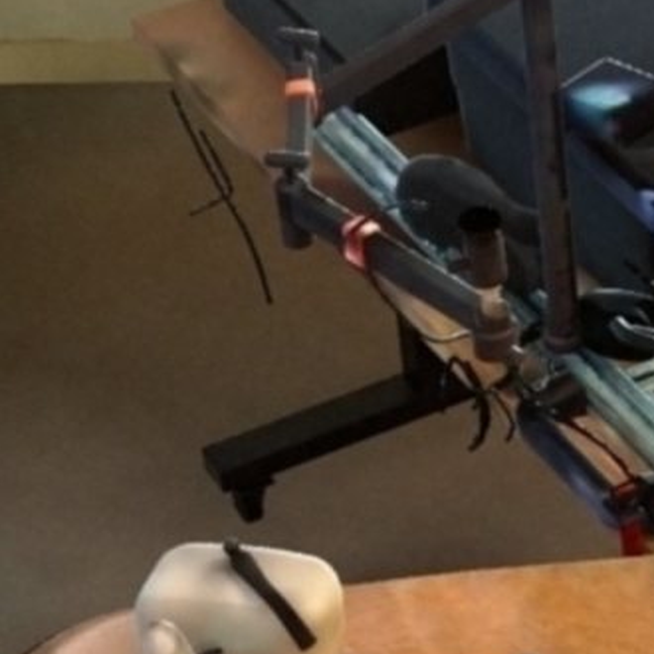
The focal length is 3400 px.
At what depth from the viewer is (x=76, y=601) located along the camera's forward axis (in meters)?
4.08

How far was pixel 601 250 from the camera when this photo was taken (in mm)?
3143

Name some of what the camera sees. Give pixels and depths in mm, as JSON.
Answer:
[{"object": "white vr headset", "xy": [264, 587], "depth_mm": 2658}]

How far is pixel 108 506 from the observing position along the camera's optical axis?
4.23 metres

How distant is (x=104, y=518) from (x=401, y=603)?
4.786 feet

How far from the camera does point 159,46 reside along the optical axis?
11.984 feet

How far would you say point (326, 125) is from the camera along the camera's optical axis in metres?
3.42

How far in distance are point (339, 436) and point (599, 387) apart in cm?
110.2

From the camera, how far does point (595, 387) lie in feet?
9.89

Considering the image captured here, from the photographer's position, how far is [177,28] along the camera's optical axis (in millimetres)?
3680

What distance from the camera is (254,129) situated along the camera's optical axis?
11.470 ft

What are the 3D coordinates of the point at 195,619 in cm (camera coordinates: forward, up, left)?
(269.5, -23.1, 10.4)

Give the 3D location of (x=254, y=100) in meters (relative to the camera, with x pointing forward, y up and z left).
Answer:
(3.544, 0.235, 0.075)

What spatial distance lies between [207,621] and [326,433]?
139.3 centimetres
